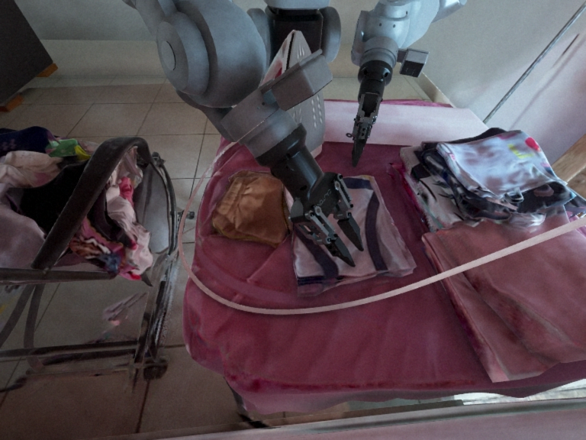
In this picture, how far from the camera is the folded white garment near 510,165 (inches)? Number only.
16.2
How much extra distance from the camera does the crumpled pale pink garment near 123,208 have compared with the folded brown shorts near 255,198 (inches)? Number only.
9.5
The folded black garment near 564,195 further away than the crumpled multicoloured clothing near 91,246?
no
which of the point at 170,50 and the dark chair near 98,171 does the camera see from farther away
dark chair near 98,171
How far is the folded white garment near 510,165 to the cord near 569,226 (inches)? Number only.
11.1
